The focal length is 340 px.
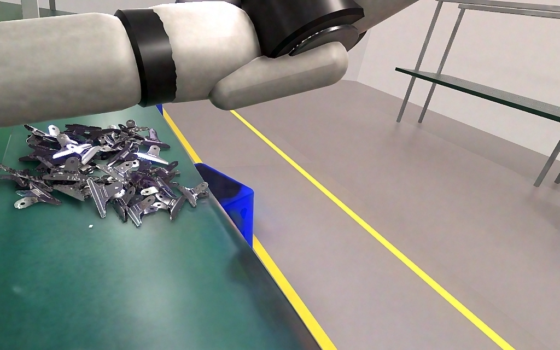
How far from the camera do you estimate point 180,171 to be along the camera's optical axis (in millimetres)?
699

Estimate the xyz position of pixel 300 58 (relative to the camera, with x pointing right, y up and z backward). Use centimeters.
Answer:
(1.5, 8.4, -24.5)

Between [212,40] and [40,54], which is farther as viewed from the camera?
[212,40]

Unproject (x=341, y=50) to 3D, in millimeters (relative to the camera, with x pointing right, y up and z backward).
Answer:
(45, 91, -249)

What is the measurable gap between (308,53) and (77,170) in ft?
1.641

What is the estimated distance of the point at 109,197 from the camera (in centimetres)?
53.8

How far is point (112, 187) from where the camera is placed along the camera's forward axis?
54.4 centimetres

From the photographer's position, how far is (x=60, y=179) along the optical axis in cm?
55.9

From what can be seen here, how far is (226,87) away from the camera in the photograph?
24.3 cm

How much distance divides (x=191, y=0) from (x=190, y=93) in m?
0.071

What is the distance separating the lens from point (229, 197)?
1.169 m

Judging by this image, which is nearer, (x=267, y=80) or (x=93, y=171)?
(x=267, y=80)

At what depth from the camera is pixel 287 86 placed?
25.0 centimetres

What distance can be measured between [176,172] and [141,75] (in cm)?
50.0

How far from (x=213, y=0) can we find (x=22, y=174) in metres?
0.507

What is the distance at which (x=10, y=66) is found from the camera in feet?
0.580

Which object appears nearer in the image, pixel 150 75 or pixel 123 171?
pixel 150 75
